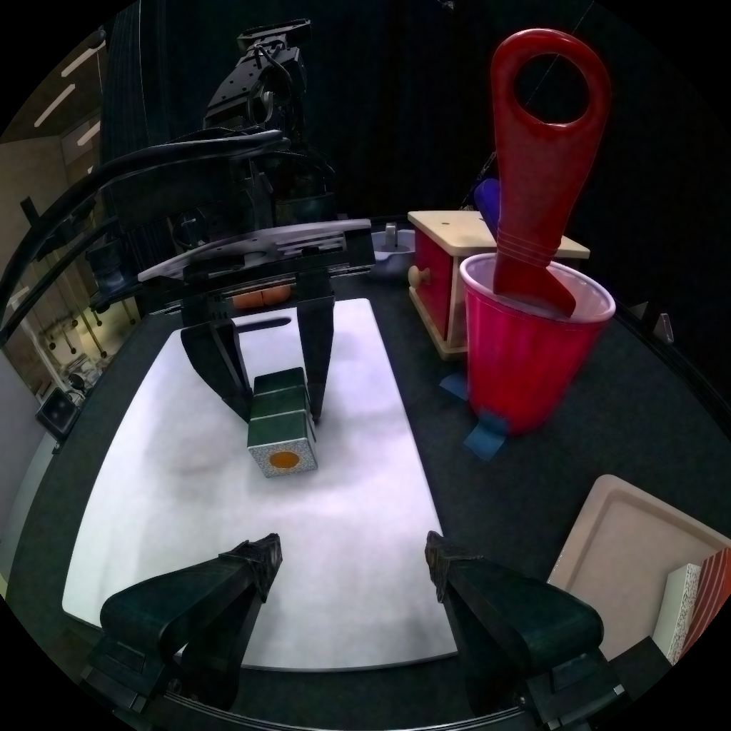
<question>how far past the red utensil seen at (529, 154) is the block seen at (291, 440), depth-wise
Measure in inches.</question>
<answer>4.3</answer>
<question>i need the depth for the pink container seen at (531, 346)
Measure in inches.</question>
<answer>5.3</answer>
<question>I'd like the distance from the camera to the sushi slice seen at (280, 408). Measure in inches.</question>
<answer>7.0</answer>
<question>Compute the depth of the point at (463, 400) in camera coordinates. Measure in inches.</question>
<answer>9.1</answer>
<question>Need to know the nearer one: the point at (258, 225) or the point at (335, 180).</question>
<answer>point at (258, 225)</answer>
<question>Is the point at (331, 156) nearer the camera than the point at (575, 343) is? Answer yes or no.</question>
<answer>no</answer>
